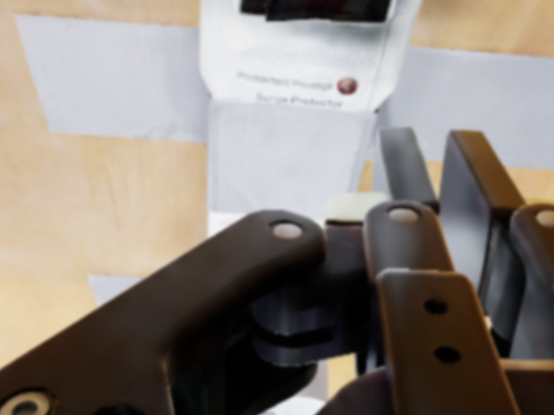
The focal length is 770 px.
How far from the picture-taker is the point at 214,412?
0.106m

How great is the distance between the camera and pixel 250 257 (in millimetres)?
107

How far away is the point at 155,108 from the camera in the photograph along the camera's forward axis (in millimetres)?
239

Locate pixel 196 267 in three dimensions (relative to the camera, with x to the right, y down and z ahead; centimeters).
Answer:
(-1.1, 0.8, 10.5)

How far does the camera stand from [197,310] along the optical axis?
97 mm

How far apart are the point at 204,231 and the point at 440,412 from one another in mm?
220

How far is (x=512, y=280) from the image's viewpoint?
122 mm

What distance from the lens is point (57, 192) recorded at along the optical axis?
275mm

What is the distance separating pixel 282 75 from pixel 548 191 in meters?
0.124

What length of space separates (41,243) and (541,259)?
0.753 ft

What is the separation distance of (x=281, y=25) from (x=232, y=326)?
0.084m

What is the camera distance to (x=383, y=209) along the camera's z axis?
0.396 feet

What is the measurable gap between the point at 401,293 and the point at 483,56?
143mm

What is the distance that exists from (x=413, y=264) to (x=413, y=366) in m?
0.026

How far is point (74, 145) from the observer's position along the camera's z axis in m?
0.255

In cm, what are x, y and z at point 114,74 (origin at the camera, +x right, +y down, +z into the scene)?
(-4.8, -3.9, 22.8)

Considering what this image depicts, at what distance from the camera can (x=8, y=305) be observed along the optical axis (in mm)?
338

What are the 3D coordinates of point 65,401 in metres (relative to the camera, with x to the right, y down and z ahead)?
(-0.022, 0.020, 0.082)
